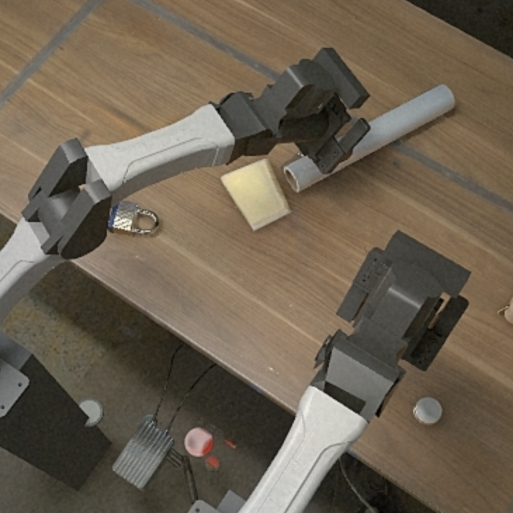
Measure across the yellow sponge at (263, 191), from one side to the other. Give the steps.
Physical span: about 7.8 cm
Opposite edges: (236, 204), (279, 184)
Apparent span = sqrt((279 - 236)^2 + (204 - 184)^2) = 47 px
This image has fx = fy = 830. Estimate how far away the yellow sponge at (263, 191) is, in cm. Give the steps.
Depth = focal length * physical span / apparent span = 830 * 7.8 / 47 = 137.7 cm
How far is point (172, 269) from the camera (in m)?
1.302
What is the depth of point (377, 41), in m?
1.458
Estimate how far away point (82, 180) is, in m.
1.008
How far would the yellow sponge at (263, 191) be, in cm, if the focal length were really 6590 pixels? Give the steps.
Depth = focal length * physical span / apparent span = 6590 * 7.8 / 47 = 1093.7 cm
